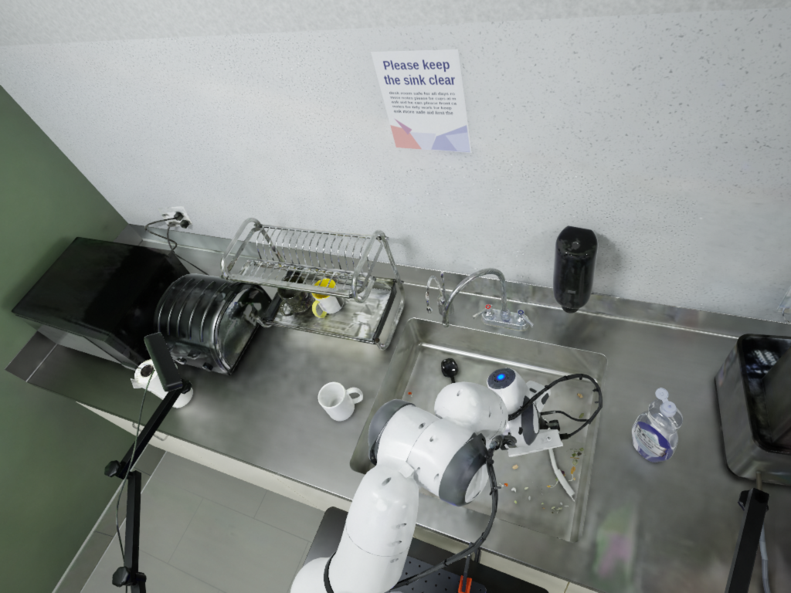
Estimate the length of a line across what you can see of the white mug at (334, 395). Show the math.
Real span ≈ 12.1 cm
Edge pixels: (322, 387), (353, 409)
Span in the image = √((353 - 322)² + (409 - 387)²) = 38 px
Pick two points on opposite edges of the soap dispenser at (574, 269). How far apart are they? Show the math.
Real span ≈ 10.1 cm
Edge pixels: (553, 267), (594, 272)
Span in the image = √((594 - 553)² + (272 - 267)²) = 41 px
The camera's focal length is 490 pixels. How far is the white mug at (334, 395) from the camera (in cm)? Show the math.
Depth = focal length · real span / span in the image = 490 · 12.1 / 38 = 156.0 cm
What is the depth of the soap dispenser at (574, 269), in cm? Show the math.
Depth = focal length · real span / span in the image = 490 · 10.1 / 41 = 120.7 cm
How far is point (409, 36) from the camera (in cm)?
100.3
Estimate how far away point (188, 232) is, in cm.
205.0
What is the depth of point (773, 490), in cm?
115.1
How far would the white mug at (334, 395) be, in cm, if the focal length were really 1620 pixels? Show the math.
Depth = focal length · real span / span in the image = 1620 · 12.1 / 38 = 515.8 cm
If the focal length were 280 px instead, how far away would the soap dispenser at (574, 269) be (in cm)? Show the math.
Depth = focal length · real span / span in the image = 280 · 10.1 / 41 = 69.0 cm
